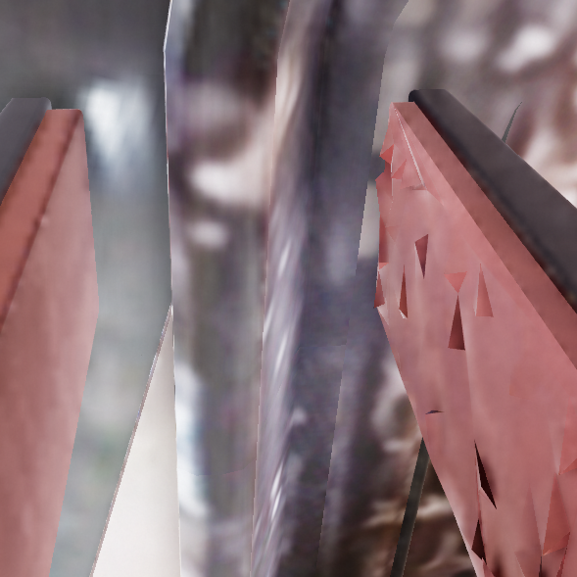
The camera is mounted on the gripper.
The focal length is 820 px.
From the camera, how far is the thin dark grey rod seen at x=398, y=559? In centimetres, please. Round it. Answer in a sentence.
The camera sees the thin dark grey rod seen at x=398, y=559 at a depth of 15 cm.
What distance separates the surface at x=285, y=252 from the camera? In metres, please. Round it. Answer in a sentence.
The camera is separated from the surface at x=285, y=252 by 0.09 m.
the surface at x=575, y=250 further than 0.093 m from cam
no
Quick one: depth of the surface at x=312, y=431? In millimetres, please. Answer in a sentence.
The surface at x=312, y=431 appears at a camera distance of 124 mm.
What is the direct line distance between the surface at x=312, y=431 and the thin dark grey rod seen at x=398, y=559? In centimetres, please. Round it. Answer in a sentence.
distance from the surface at x=312, y=431 to the thin dark grey rod seen at x=398, y=559 is roughly 4 cm
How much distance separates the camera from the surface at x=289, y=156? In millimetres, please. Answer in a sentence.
The z-distance from the camera to the surface at x=289, y=156 is 77 mm.
